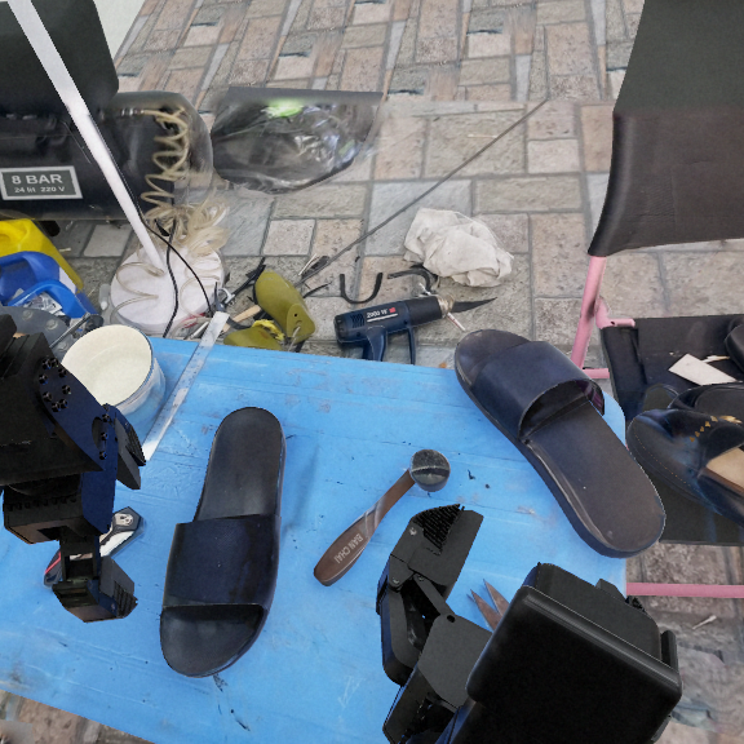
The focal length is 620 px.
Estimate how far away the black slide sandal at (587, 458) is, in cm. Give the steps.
Real size: about 28.0 cm
Edge pixels: (484, 329), (654, 543)
Size in pixels = sqrt((654 - 484)^2 + (543 - 329)^2) = 273 px
Distance from the camera = focal length * real size / size in pixels = 620 * 28.0 / 273 = 63.6 cm
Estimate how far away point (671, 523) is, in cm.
75.5
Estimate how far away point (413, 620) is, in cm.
32.5
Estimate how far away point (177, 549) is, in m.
0.599
